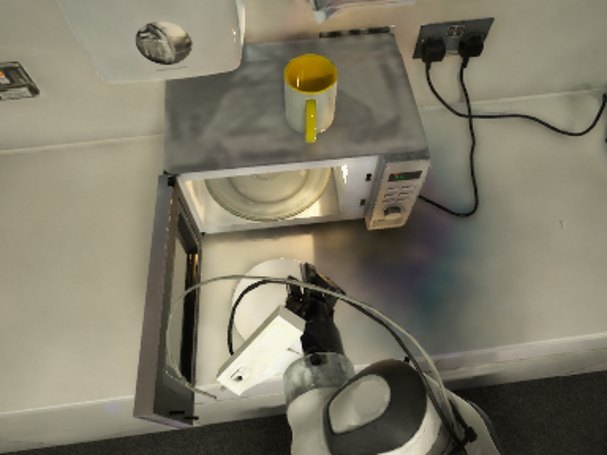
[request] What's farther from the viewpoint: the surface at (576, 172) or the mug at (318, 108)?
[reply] the surface at (576, 172)
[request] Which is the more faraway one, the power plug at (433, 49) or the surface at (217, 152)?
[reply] the power plug at (433, 49)
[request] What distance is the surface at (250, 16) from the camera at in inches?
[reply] 32.4 inches
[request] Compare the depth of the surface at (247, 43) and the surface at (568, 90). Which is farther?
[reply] the surface at (568, 90)
